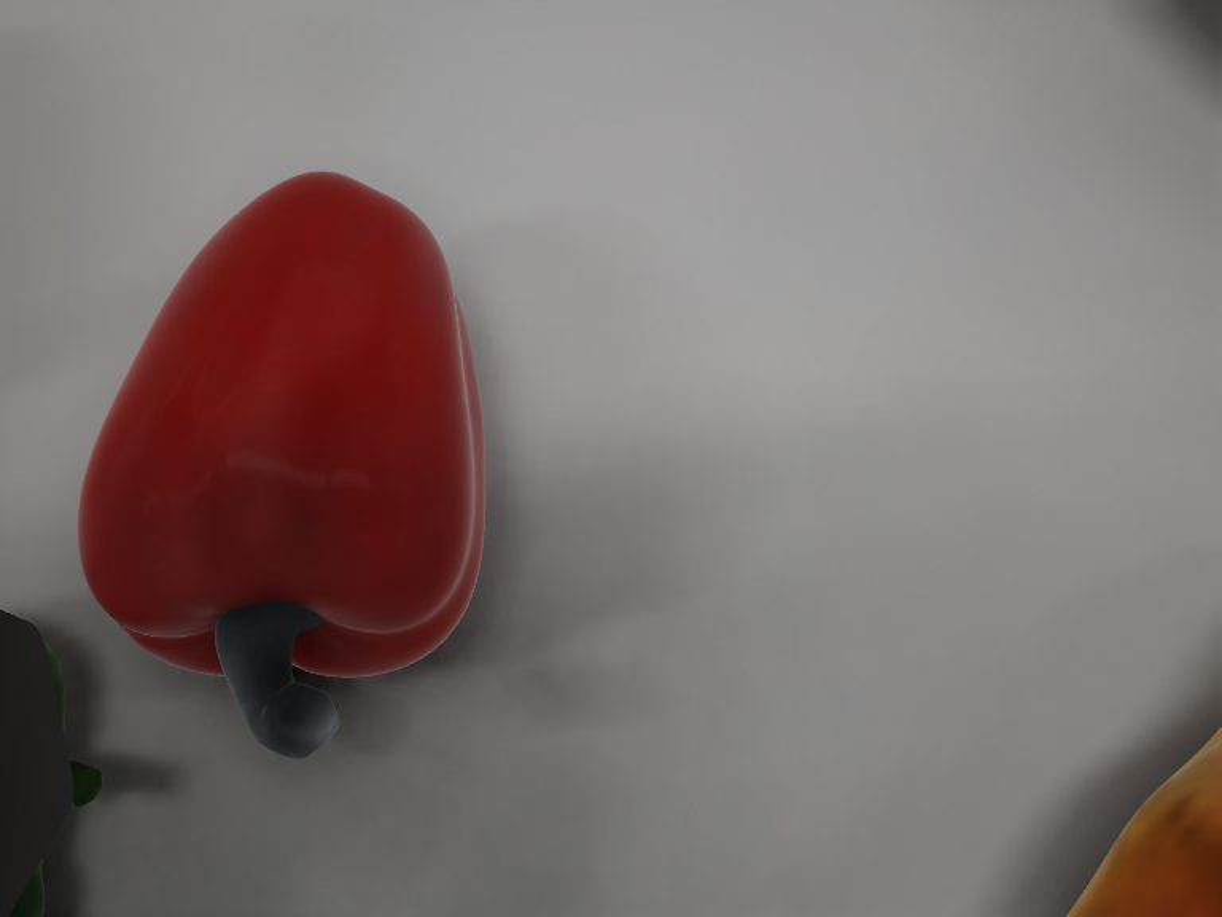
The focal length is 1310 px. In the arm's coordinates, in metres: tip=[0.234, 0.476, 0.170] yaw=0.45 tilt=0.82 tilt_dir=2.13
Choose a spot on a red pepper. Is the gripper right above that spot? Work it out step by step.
Red pepper: at (331, 355)
Going straight down, the gripper lands at: (758, 886)
Gap right in the picture ~ -0.058 m
Gap up in the picture ~ 0.071 m
Picture right, in the arm's axes = (cos(yaw), sin(yaw)) = (cos(0.45), sin(0.45)) = (0.900, 0.435)
Picture up, in the arm's axes = (-sin(yaw), cos(yaw)) = (-0.435, 0.900)
Move = gap right * picture right + gap up * picture up = -0.058 * (0.900, 0.435) + 0.071 * (-0.435, 0.900) = (-0.083, 0.039) m
New position = tip + move = (0.234, 0.476) + (-0.083, 0.039) = (0.151, 0.515) m
Length of the move = sqrt((-0.083)**2 + 0.039**2) = 0.092 m
Lined up (within 0.02 m)? 0.092 >= 0.02, so no
